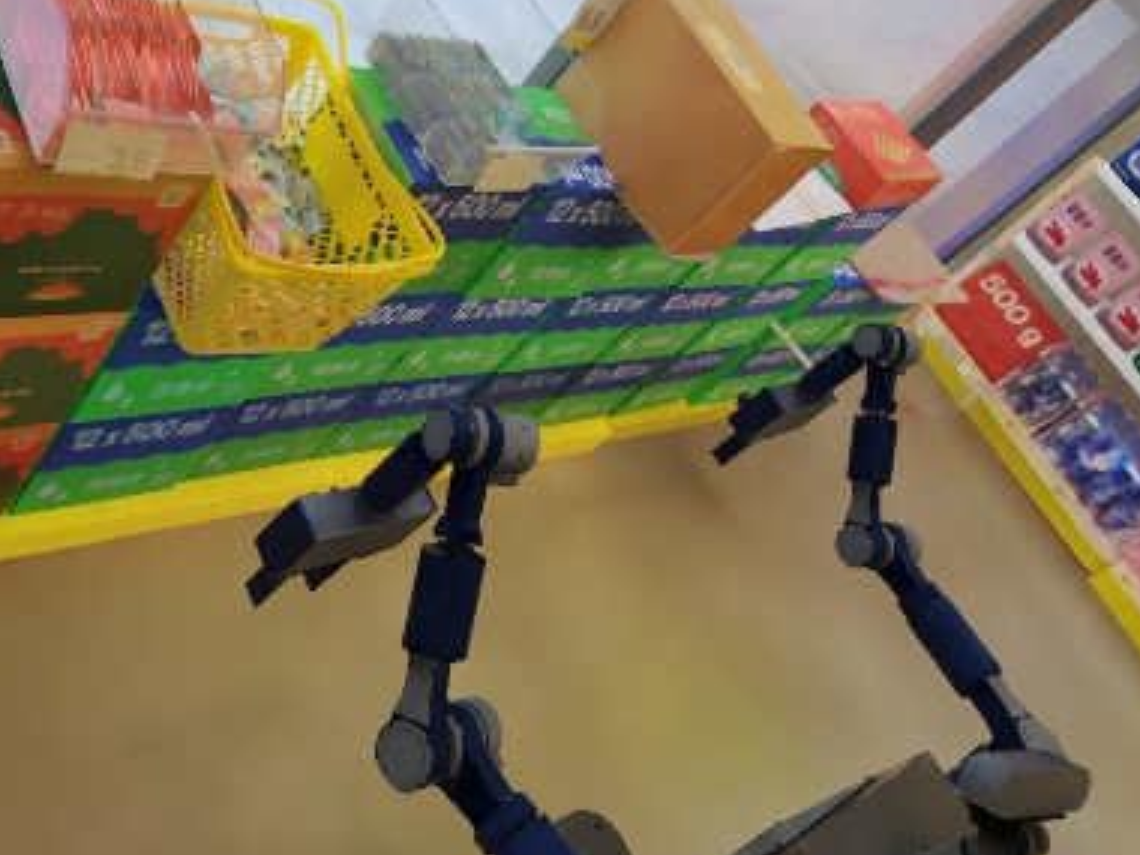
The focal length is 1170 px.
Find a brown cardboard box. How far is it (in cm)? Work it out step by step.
Pixel: (721, 136)
Endpoints: (613, 15), (761, 218)
Size in pixels = √((761 - 613)² + (218 - 15)²) = 251 px
True size ≈ 39.9 cm
Depth = focal length · true size / size in pixels = 1170 · 39.9 / 251 = 186.0 cm
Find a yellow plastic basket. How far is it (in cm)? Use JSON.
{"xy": [328, 166], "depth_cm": 166.7}
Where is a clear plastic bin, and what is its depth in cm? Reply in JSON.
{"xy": [424, 19], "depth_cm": 158.0}
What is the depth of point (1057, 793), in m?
1.10
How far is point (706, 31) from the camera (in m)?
1.79
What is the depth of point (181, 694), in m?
1.90
